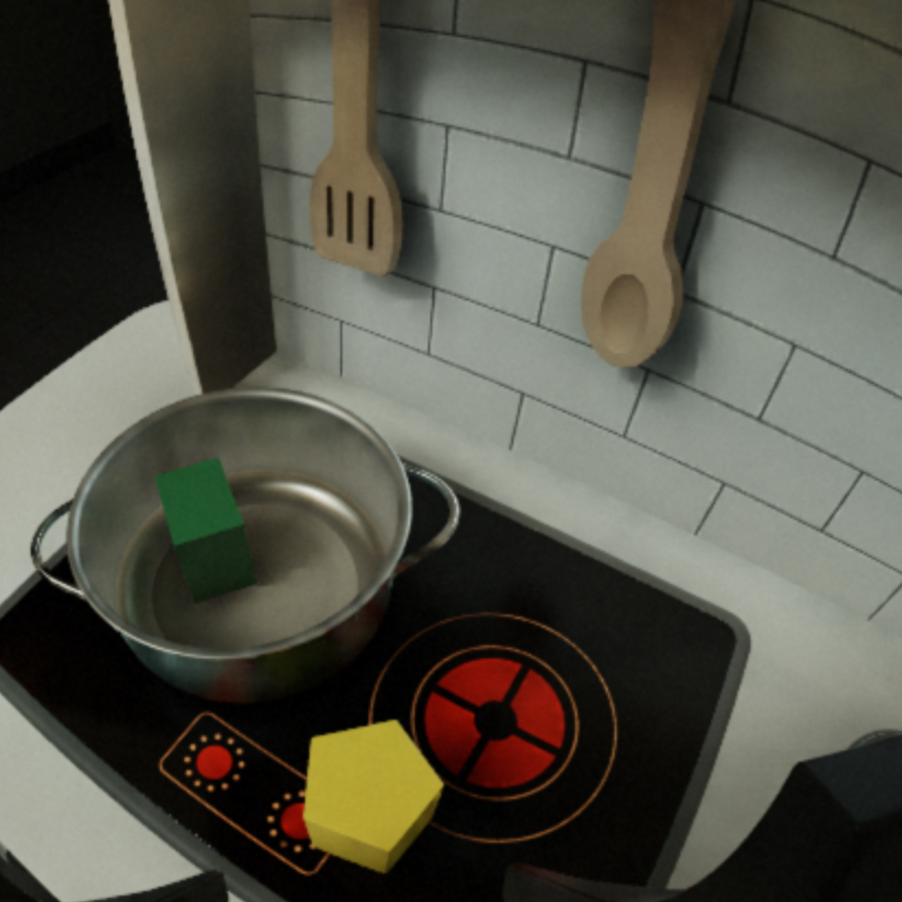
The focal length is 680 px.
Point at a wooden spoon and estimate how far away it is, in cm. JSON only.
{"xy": [630, 286], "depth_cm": 21.4}
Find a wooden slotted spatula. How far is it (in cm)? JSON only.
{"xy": [339, 220], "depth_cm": 26.3}
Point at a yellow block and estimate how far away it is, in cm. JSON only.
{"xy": [376, 778], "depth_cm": 17.7}
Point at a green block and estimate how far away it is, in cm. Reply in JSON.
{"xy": [194, 534], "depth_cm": 23.4}
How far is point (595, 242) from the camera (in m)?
0.23
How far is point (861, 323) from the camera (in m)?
0.19
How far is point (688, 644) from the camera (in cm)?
24.9
